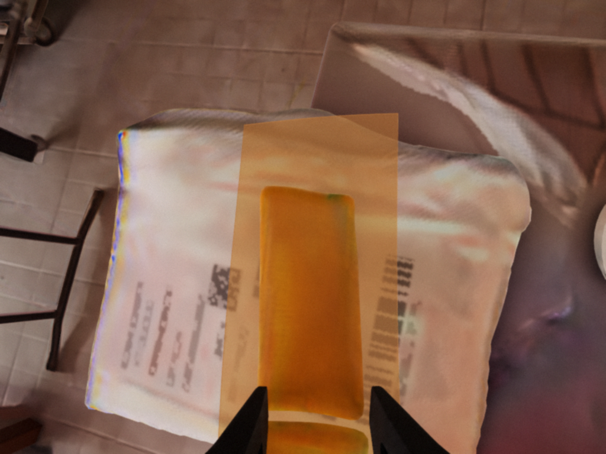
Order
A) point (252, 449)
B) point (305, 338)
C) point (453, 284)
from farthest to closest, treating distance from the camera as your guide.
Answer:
point (453, 284) → point (305, 338) → point (252, 449)

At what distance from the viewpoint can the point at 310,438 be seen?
4.40 inches

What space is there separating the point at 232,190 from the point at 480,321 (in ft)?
0.422

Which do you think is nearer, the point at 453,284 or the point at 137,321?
the point at 453,284

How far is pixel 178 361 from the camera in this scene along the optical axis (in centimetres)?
17.3

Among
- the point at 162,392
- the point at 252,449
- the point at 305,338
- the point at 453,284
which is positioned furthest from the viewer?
the point at 162,392

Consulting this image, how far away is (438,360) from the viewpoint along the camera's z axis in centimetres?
14.9

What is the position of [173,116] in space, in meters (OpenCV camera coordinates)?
(-0.067, -0.057, 0.181)

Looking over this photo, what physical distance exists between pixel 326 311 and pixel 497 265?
0.088m

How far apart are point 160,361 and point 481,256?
16.1cm

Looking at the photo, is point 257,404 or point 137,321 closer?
point 257,404

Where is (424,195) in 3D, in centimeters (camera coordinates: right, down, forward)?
(5.3, -1.4, 15.4)

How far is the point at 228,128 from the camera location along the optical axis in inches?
7.00

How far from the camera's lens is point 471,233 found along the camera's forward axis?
0.505 feet

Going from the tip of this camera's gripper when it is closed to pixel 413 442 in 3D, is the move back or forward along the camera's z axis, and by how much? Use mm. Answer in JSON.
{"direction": "back", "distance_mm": 34}

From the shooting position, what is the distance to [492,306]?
0.507 feet

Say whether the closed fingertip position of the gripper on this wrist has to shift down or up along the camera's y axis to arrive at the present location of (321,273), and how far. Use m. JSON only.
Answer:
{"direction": "up", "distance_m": 0.039}

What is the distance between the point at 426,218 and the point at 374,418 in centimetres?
8.7

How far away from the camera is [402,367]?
0.149 meters

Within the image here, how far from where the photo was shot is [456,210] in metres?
0.154

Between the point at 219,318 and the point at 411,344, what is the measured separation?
0.088 metres

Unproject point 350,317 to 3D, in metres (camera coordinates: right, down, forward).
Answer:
(0.015, 0.029, 0.112)

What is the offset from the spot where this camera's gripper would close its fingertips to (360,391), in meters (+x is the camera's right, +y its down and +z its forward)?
(0.013, -0.003, 0.002)

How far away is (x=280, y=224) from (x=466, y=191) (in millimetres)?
88

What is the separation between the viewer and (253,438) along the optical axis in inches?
3.14

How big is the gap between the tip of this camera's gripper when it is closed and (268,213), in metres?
0.062

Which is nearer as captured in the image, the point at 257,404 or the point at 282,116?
the point at 257,404
